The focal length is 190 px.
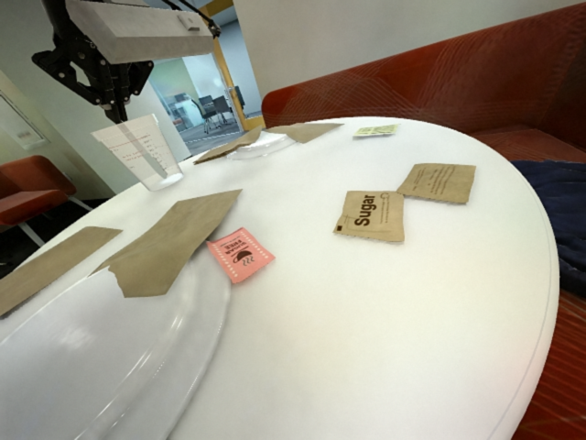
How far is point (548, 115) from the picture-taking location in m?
0.720

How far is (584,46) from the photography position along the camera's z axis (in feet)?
1.993

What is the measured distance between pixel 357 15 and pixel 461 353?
129.3cm

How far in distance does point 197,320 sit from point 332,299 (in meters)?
0.083

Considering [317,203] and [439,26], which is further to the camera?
[439,26]

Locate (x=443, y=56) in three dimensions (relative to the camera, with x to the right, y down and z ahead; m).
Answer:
(0.574, -0.623, 0.720)

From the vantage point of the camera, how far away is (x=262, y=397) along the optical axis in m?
0.084

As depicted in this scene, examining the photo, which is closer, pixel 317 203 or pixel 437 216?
pixel 437 216

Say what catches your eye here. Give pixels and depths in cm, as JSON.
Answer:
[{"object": "pink sweetener packet", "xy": [247, 250], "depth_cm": 15.7}, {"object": "brown sugar packet", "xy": [355, 221], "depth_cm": 15.2}, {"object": "clear cup", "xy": [147, 142], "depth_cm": 30.5}, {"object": "brown napkin", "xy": [148, 270], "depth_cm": 14.9}]

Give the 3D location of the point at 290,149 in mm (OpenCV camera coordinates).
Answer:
(-4, -127, 343)

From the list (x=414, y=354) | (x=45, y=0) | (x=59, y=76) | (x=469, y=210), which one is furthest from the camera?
(x=59, y=76)

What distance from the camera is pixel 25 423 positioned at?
3.44 inches

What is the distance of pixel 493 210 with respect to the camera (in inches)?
5.15

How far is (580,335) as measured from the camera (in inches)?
10.85

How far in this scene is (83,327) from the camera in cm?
12.3

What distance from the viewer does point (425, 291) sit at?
0.101 metres

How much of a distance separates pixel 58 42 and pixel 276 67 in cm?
111.6

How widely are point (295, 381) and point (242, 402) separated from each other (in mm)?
25
